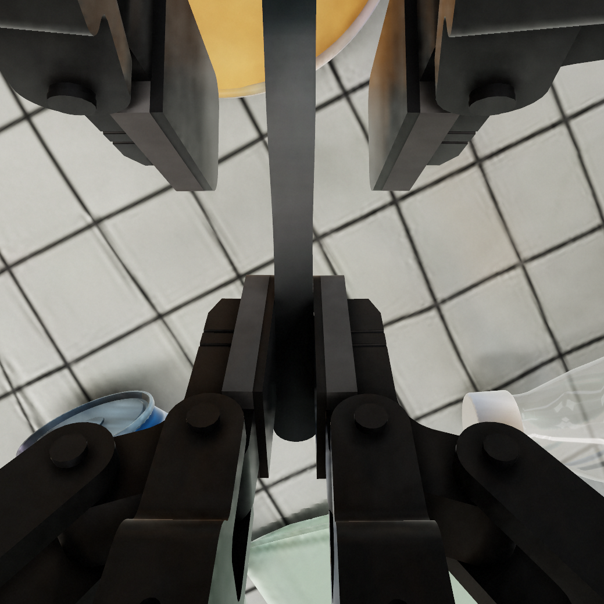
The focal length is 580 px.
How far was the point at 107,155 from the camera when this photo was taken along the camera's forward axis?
0.786 feet

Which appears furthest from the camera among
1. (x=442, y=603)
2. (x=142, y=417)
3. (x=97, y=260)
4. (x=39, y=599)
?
(x=97, y=260)

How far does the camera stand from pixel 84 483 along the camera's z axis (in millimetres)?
80

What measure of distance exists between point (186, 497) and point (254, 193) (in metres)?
0.180

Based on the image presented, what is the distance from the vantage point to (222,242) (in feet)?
0.817

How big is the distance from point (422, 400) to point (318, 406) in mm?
181

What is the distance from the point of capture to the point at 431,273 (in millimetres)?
251

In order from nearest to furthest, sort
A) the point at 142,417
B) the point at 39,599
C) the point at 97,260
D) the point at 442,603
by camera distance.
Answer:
the point at 442,603, the point at 39,599, the point at 142,417, the point at 97,260

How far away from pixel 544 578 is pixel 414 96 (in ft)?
0.239

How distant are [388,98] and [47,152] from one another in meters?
0.196

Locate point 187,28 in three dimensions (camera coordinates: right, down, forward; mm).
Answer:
(-16, -39, 83)

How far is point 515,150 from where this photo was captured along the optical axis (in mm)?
237

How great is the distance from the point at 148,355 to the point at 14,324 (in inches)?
2.33

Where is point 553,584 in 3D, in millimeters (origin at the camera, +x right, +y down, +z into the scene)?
(38, 42, 88)

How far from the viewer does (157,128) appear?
0.076m

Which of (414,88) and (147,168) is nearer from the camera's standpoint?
(414,88)

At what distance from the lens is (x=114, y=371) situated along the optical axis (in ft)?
0.869

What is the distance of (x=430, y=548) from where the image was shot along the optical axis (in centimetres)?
6.6

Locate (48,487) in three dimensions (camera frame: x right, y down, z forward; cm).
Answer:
(-3.4, 2.5, 8.0)

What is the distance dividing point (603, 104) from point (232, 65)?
15.4cm

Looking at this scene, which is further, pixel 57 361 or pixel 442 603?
pixel 57 361

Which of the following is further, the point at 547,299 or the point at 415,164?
the point at 547,299

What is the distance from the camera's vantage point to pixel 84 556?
0.293 ft
